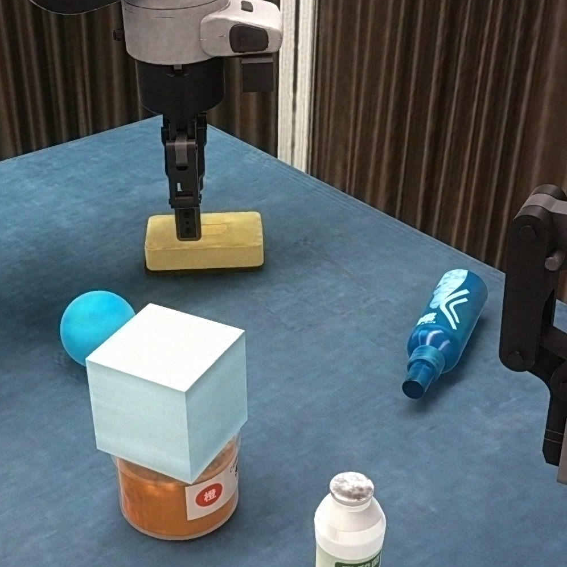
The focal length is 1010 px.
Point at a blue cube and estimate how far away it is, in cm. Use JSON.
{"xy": [164, 405], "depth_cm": 58.1}
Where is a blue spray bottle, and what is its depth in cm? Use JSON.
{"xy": [465, 297], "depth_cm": 81.4}
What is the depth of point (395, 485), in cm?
68.8
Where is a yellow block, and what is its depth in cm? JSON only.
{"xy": [242, 247], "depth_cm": 92.8}
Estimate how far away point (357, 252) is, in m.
0.965
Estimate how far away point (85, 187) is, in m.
1.117
